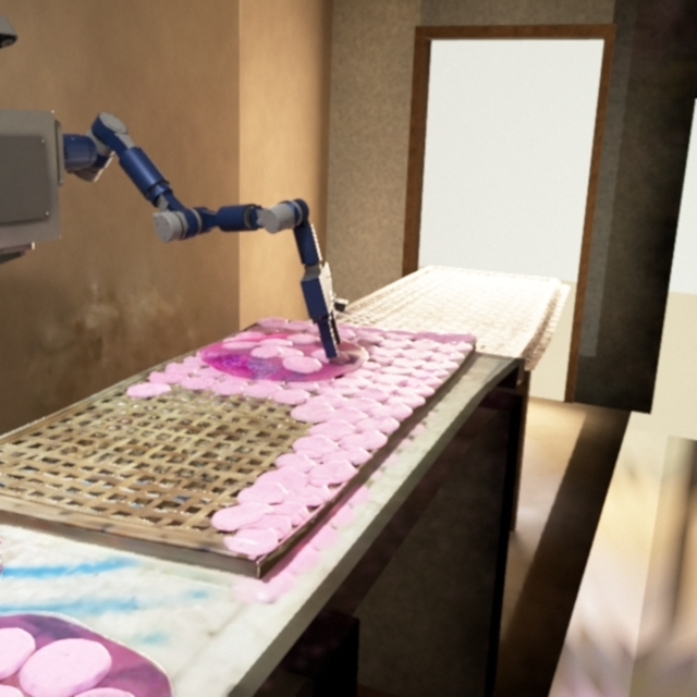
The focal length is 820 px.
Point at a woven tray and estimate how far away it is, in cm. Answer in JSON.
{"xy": [27, 516], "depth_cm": 110.5}
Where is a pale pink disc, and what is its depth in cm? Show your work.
Position in the image: (70, 668)
Opposite edges: (21, 668), (109, 668)
Size in pixels = 109 - 21 = 88 px
Physical size ≈ 8.7 cm
Depth = focal length · physical size / size in pixels = 820 · 8.7 / 88 = 81.1 cm
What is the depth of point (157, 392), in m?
1.615
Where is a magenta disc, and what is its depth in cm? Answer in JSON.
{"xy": [245, 367], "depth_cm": 173.9}
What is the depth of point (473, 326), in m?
2.503
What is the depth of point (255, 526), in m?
1.089
